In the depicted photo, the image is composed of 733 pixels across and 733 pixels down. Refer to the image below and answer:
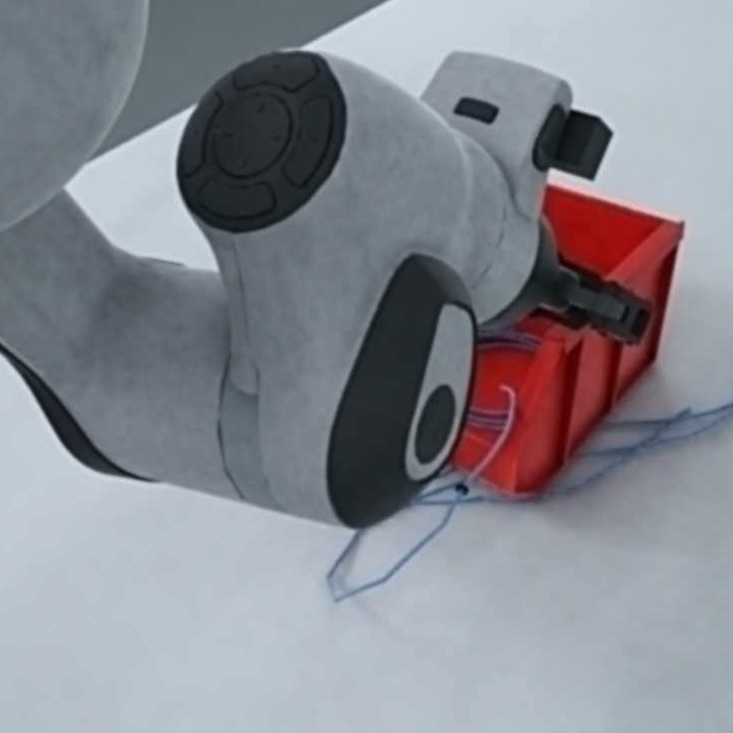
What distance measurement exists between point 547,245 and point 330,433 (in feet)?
0.66

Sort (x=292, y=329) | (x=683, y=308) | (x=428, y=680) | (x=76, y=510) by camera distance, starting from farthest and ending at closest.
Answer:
(x=683, y=308) → (x=76, y=510) → (x=428, y=680) → (x=292, y=329)

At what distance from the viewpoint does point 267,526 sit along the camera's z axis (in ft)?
2.54

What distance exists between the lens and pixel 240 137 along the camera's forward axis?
1.229 feet

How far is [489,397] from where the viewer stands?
33.45 inches

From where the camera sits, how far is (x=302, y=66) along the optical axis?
14.71 inches

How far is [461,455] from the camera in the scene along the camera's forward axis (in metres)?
0.74

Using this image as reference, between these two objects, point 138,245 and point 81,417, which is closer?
point 81,417

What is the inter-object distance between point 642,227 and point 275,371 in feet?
1.61

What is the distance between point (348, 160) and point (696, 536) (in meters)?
0.47

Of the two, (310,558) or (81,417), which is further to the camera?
(310,558)

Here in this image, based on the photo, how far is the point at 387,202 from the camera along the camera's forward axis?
1.245 ft

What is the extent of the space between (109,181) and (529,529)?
71.1cm

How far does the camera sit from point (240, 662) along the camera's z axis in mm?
685

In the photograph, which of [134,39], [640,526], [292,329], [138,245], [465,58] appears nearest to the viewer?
[134,39]

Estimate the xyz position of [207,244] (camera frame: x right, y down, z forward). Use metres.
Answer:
(-0.163, -0.125, 1.092)

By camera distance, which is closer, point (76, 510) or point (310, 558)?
point (310, 558)

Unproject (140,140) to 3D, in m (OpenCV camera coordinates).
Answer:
(-0.274, -0.274, 1.298)

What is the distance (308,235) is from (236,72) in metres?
0.07

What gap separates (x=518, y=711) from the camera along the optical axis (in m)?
0.63

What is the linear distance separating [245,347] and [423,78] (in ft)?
3.34

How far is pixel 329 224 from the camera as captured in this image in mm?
364

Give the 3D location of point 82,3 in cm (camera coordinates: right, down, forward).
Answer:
(-6.0, -7.7, 22.8)
